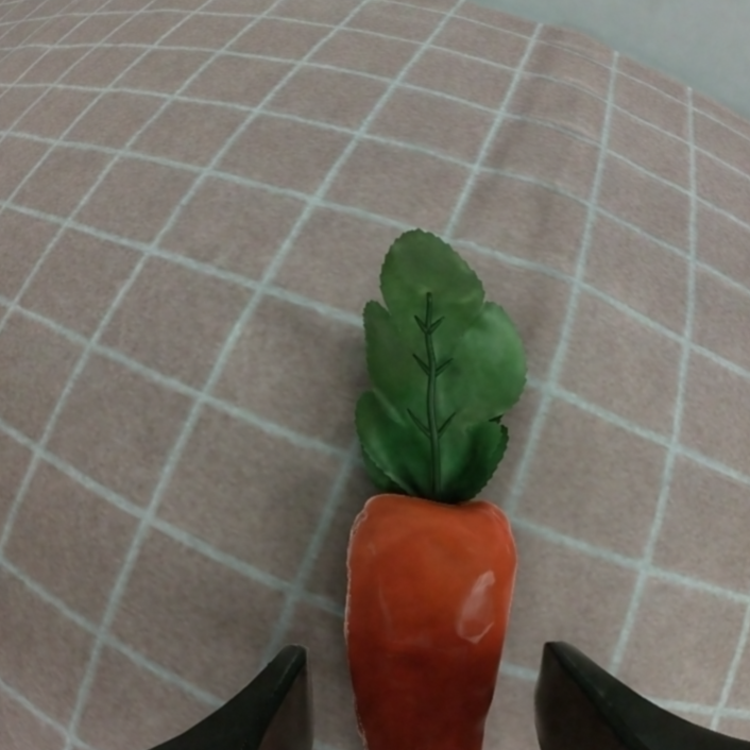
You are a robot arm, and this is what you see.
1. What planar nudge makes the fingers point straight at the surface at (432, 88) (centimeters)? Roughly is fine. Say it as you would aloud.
one centimetre to the right; nineteen centimetres up
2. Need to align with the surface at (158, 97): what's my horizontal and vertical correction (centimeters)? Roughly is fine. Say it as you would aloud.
twelve centimetres to the left; nineteen centimetres up
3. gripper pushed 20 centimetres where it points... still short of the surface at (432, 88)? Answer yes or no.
no
